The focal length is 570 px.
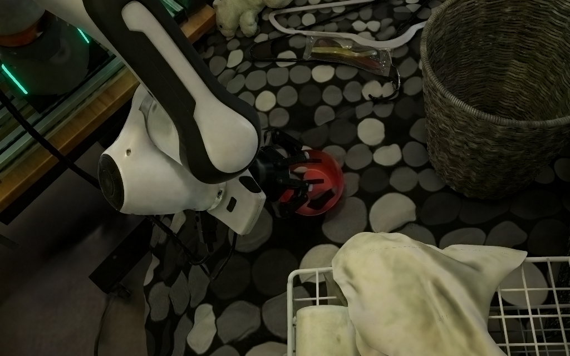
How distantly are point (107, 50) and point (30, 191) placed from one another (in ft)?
1.040

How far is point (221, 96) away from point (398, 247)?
0.239 metres

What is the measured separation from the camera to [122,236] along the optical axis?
1833mm

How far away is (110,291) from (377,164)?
38.94 inches

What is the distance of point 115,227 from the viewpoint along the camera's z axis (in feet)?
6.061

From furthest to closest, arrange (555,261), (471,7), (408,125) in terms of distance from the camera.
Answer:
(408,125) > (471,7) > (555,261)

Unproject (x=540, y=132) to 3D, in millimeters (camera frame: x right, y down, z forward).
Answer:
(344, -61, 760)

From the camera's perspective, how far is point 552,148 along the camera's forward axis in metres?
0.824

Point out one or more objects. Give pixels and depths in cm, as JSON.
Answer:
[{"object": "wicker basket", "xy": [462, 138], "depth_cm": 83.5}, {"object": "clear plastic packet", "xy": [337, 49], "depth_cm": 106.9}]

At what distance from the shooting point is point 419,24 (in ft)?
3.701

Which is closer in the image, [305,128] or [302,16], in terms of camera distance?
[305,128]

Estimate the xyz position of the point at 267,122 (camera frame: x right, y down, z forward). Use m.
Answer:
(-0.033, -0.106, 1.079)

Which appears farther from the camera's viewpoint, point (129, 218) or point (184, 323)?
point (129, 218)

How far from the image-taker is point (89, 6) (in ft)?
1.616

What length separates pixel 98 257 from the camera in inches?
71.35

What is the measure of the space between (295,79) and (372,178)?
0.812 feet

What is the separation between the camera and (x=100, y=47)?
1082 mm

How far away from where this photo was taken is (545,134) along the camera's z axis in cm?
76.1
